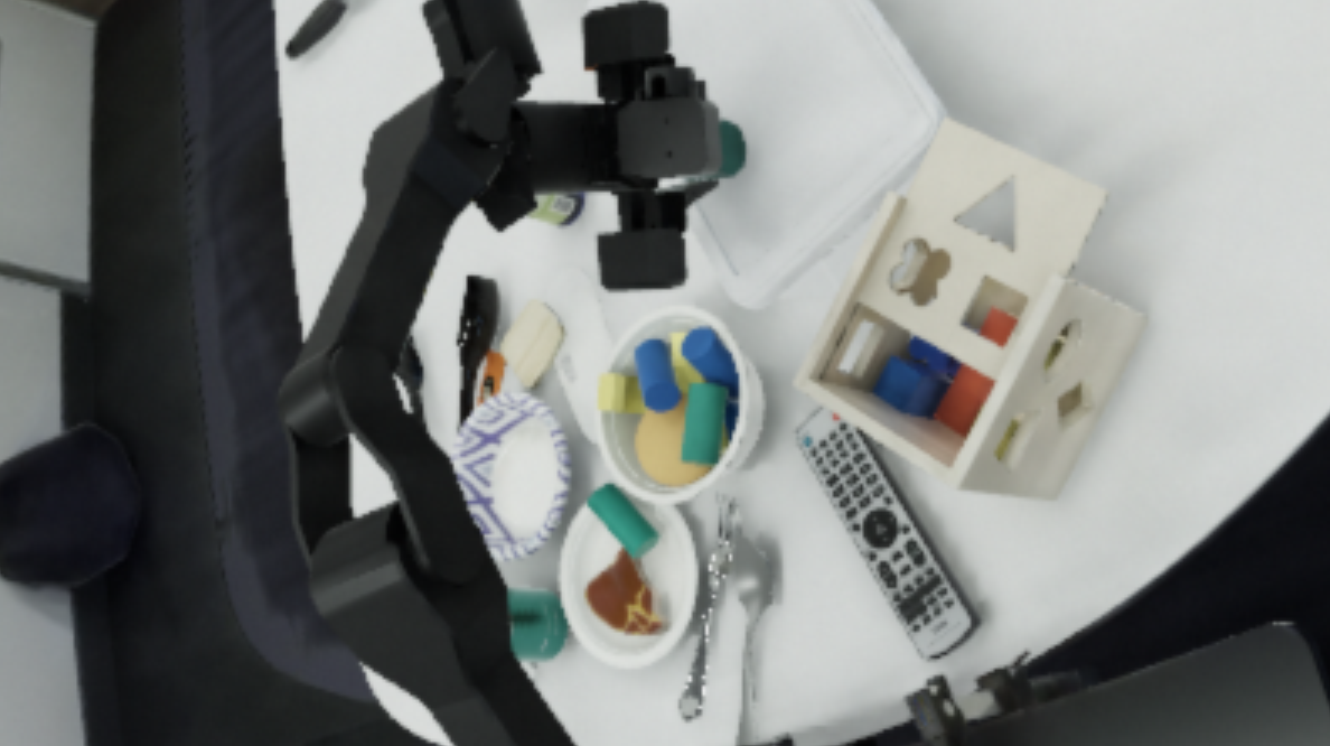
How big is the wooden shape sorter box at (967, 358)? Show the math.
Actual size ≈ 19.5 cm
Endpoints: (915, 463), (1061, 171)
Size in the image = sqrt((1061 - 915)^2 + (463 - 171)^2) = 326 px
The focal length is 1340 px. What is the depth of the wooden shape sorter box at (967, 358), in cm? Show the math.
Depth = focal length * actual size / size in the image = 1340 * 19.5 / 326 = 80.2 cm
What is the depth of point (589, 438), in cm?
112.2
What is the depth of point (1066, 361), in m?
0.814
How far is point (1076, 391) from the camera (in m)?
0.882
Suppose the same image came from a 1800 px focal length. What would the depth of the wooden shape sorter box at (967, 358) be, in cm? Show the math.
Depth = focal length * actual size / size in the image = 1800 * 19.5 / 326 = 107.7 cm
